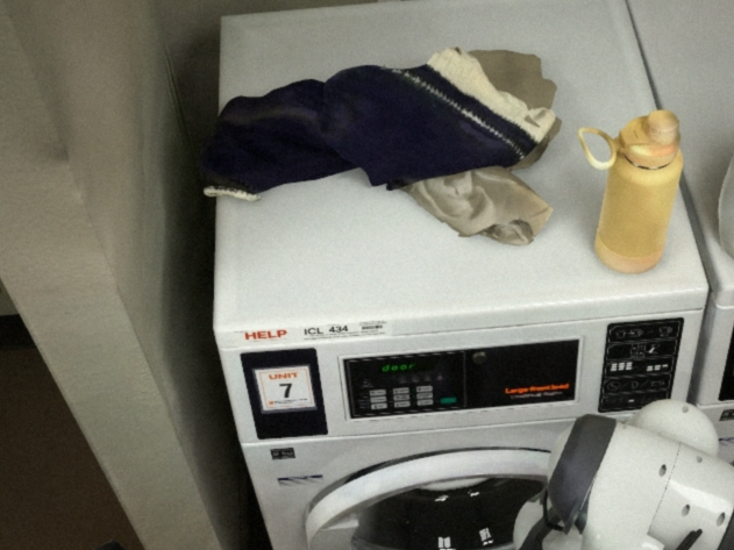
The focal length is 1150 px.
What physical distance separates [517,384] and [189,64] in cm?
96.3

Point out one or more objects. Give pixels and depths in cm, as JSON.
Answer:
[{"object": "black control panel", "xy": [526, 381], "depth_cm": 168.0}, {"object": "grey beige cloth", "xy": [500, 206], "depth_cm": 163.6}, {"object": "yellow water bottle", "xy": [632, 241], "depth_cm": 153.4}, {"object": "navy blue cloth", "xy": [327, 130], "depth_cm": 161.7}]

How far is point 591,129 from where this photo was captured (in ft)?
4.743

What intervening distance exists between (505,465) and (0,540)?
4.537 feet

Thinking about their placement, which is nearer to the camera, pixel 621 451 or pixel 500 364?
pixel 621 451

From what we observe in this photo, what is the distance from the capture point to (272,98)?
5.514ft

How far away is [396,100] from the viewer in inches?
64.46

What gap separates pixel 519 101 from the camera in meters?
1.699

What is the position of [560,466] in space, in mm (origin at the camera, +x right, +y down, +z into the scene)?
(186, 184, 1104)

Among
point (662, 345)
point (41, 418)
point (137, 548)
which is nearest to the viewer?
point (662, 345)

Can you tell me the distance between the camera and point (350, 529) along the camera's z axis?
6.262 ft

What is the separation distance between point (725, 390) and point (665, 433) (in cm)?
59.9

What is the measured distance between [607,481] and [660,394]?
2.190 feet

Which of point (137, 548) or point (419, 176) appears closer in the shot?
point (419, 176)

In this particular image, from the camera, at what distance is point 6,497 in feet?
8.852

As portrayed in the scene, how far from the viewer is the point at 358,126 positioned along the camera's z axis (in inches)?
64.20

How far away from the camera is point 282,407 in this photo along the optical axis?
1692 millimetres

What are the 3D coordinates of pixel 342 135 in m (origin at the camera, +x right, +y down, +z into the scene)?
(-0.034, -0.197, 1.621)
